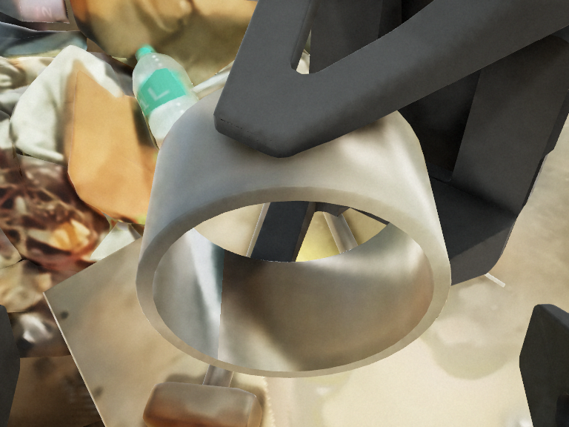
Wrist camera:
how far in front of the tool tip is the grey ring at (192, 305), along the approach
A. 0.7 inches B. 1.6 inches
A. 0.7 inches

What's the distance between the gripper's fingertips and the point at (310, 147)?
A. 2.3 inches B. 1.3 inches
B. 1.3 inches

what sideways move puts the gripper in line with the grey ring?
0.6 inches left

The gripper tips — how far from the point at (230, 142)?
A. 0.5 inches B. 0.8 inches C. 0.3 inches D. 1.3 inches
D. 1.3 inches

Going 0.8 inches along the direction the fingers point: short of the point at (267, 122) still?
A. Yes B. No
B. No

